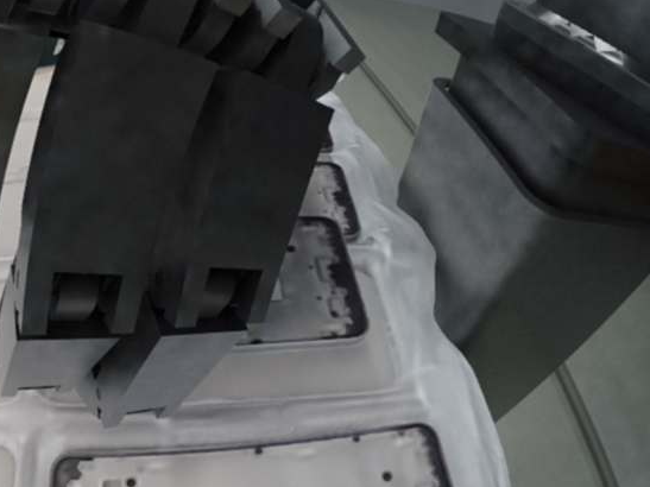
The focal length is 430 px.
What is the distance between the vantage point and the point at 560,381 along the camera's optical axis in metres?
1.38

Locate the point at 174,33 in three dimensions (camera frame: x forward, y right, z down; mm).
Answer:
(66, -25, -37)

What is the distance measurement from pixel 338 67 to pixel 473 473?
0.17m

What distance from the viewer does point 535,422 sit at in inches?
48.83

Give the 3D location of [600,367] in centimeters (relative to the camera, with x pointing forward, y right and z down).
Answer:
(146.2, 112.7, 45.3)

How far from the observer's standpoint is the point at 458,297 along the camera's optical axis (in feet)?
0.77

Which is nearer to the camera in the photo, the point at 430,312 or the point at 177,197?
the point at 177,197

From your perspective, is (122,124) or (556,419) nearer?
(122,124)

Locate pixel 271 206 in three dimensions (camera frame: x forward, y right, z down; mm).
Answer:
(91, -11, -8)

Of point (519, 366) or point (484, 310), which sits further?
point (519, 366)

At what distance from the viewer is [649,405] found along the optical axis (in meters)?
1.36

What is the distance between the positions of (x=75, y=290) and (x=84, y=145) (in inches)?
1.19

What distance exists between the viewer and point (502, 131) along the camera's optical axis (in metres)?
0.21

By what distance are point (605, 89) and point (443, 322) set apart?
0.522 ft

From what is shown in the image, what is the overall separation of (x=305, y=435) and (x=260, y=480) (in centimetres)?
3.1

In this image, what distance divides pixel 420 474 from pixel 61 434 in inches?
6.08

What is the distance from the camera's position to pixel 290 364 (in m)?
0.20

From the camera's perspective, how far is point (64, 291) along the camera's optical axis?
74 mm

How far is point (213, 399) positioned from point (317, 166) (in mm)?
180

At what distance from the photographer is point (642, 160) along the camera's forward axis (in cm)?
15.1

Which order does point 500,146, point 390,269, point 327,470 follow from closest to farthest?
point 327,470 < point 500,146 < point 390,269

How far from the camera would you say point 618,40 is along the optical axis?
0.499 feet

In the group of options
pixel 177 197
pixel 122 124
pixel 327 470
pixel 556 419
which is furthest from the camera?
pixel 556 419
